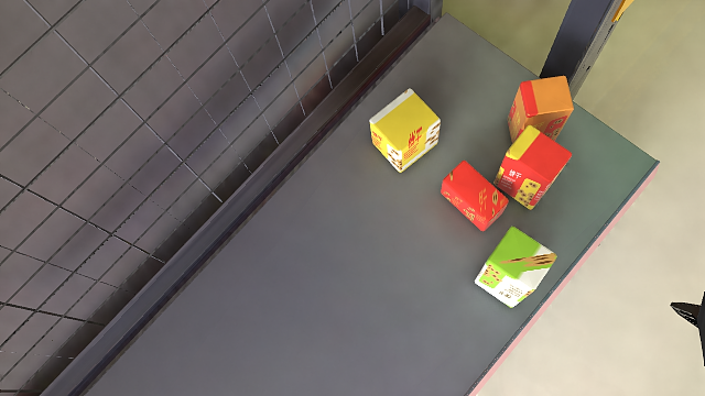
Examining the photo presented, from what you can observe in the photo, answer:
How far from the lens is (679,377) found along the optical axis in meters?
0.851

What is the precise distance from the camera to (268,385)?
0.722 metres

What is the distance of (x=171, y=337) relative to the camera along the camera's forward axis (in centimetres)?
74.7

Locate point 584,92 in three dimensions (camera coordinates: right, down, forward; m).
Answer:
(0.353, -0.160, 0.978)

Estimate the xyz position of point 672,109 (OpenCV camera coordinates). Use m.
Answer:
(0.478, -0.133, 0.959)

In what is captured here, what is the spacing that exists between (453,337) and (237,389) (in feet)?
0.821

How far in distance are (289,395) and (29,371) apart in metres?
0.305

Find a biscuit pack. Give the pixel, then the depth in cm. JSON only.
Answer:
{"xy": [405, 128], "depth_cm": 72.1}

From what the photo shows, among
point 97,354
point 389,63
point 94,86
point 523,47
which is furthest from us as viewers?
point 523,47

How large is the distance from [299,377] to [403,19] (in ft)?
1.539

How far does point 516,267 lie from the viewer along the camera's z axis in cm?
60.9

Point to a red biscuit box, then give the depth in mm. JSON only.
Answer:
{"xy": [533, 160], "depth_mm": 662}

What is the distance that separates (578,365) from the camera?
2.840 ft

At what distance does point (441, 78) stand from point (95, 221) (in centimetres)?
44.4

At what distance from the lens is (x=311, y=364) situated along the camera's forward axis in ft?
2.378

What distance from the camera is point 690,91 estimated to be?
96.5cm

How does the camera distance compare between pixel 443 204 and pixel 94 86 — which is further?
pixel 443 204

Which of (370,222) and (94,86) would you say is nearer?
(94,86)

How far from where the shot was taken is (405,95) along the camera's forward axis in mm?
732
